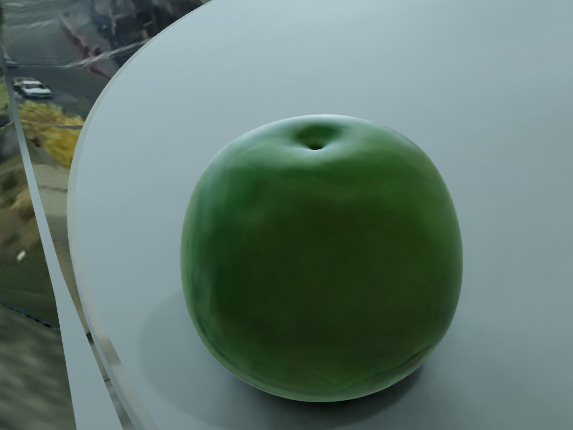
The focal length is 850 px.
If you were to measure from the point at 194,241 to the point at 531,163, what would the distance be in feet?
0.645

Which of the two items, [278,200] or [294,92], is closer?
[278,200]

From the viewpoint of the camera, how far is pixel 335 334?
0.209m

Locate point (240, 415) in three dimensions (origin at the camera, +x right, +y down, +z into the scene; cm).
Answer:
(-1.3, 5.6, 23.9)

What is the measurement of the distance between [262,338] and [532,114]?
0.251 meters

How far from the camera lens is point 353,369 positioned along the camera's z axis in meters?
0.215

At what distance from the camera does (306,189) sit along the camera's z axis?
0.685 ft

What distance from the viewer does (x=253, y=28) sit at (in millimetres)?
569

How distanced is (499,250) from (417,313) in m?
0.103

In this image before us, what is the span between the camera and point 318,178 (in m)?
0.211

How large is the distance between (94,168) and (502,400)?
22.3 cm

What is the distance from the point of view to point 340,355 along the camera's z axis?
8.34 inches

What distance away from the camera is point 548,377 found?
0.245 meters

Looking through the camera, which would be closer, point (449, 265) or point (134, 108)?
point (449, 265)

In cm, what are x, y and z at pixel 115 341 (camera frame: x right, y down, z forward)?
(-5.4, 4.0, 27.2)

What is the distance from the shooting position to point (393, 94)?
0.449 m
